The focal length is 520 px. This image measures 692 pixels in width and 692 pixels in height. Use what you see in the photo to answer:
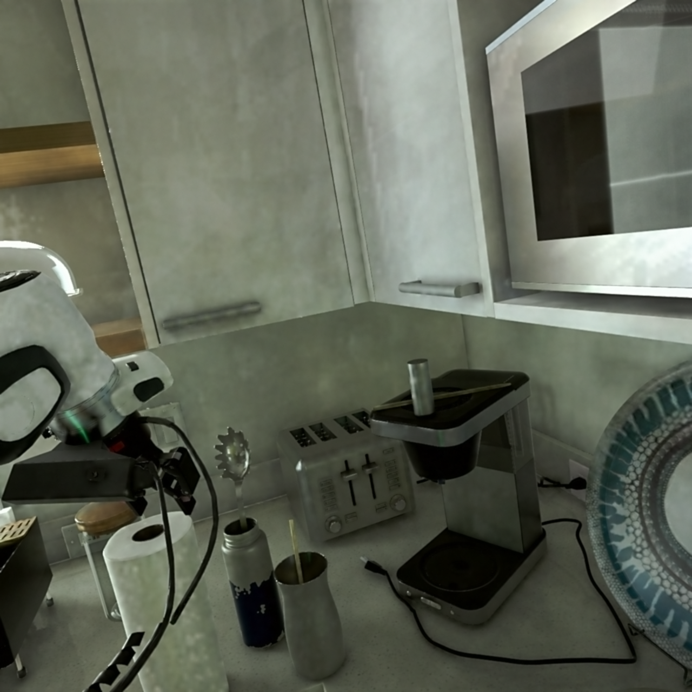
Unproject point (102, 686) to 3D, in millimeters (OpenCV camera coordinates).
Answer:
(-384, 538, 823)

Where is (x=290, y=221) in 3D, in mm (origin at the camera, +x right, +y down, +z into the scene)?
(-104, -232, 977)

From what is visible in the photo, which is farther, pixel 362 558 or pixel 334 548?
pixel 334 548

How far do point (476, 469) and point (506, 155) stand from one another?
1.868ft

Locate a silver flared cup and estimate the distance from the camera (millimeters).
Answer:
(310,600), 746 millimeters

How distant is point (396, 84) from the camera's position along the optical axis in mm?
739

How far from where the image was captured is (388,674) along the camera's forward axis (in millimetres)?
753

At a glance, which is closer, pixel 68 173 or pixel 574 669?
pixel 574 669

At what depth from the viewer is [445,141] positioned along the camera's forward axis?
2.133ft

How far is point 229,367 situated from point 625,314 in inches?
39.94

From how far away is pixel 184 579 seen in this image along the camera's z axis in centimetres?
68.3

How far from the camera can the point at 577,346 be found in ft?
3.45

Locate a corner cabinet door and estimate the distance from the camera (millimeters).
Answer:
(237, 228), 950 millimeters

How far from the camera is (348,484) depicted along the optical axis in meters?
1.10

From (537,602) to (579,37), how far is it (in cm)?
79.4

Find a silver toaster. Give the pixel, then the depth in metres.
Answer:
(317, 466), 1.080 metres

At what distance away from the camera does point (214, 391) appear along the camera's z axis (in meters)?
1.30

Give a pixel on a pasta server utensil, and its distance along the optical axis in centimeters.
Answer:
(225,443), 90.8 centimeters

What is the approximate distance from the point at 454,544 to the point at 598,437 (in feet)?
1.20

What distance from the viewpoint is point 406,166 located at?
76.6 centimetres
